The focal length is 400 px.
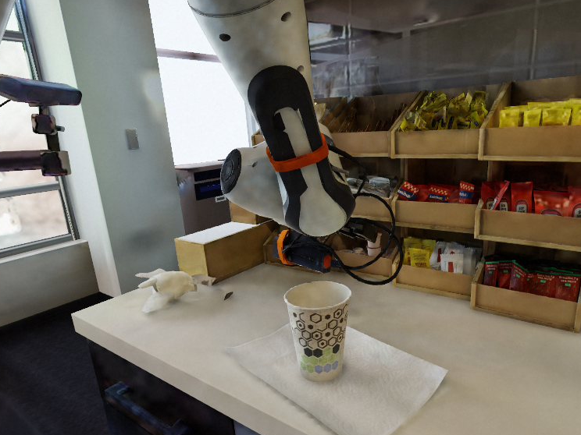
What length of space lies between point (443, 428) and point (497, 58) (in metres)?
0.684

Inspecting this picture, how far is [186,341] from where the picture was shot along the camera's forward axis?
0.663 meters

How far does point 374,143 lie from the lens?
0.786 metres

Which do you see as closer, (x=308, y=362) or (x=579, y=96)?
(x=308, y=362)

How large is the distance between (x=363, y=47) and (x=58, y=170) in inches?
26.73

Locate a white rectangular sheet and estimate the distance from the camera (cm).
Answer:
(381,383), 50.4 cm

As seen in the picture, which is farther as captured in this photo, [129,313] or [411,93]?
[411,93]

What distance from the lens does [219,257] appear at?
90.4cm

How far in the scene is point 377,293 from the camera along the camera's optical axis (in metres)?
0.778

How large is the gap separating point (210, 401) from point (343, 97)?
0.690 metres

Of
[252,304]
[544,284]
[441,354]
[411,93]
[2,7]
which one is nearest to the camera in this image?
[2,7]

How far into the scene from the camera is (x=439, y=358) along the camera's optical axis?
547mm

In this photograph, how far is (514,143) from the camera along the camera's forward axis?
1.914ft

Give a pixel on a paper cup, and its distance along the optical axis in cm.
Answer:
[322,321], 48.8 cm

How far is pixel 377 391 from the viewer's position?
489 millimetres

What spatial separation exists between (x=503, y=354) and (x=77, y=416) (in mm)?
1914

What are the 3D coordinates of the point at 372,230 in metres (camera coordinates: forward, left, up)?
(0.752, -0.158, -0.025)

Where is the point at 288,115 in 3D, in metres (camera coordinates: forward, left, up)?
(0.420, 0.001, 0.103)

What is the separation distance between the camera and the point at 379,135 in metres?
0.777
